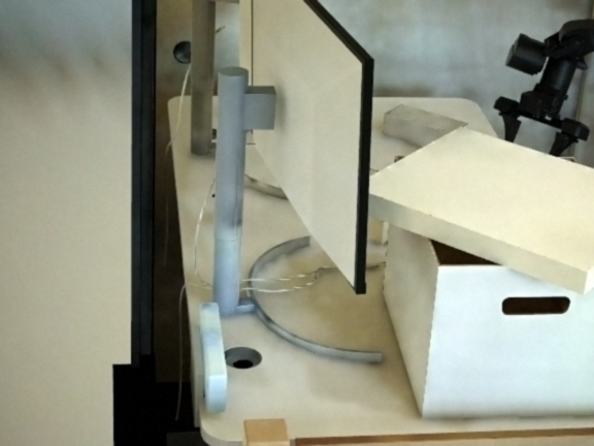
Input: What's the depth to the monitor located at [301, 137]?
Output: 6.8 feet.
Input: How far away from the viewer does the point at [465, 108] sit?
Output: 10.5 feet.
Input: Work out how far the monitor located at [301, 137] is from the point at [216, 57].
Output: 4.3 feet.
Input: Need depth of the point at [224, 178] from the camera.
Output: 7.2 feet.
